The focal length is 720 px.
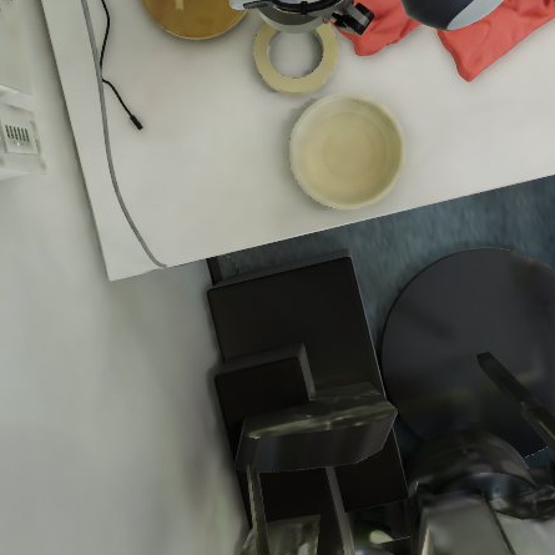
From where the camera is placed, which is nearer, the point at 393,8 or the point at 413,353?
the point at 393,8

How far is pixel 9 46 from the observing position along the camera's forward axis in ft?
2.27

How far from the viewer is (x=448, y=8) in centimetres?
52.7

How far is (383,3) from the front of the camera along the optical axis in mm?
920

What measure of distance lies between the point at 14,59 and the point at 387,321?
122.8cm

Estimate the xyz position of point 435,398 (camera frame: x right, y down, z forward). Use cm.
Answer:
(38.7, 29.2, 176.5)

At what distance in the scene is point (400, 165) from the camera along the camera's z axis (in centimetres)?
92.6

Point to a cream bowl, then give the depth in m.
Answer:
[338,150], 0.972 m

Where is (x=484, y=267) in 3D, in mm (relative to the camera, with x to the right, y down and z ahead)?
(503, -25, 1719)

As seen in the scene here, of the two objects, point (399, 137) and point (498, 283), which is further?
point (498, 283)

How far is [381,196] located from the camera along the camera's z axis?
3.061ft

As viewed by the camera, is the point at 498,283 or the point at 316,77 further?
the point at 498,283

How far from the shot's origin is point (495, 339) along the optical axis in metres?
1.74

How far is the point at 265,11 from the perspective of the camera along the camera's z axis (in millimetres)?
810

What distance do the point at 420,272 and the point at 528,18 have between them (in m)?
0.89

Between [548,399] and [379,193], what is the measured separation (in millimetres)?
1040

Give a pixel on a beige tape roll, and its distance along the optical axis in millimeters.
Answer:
(263, 60), 942 millimeters

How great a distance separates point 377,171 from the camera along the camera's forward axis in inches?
37.96

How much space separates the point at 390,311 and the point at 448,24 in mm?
1251
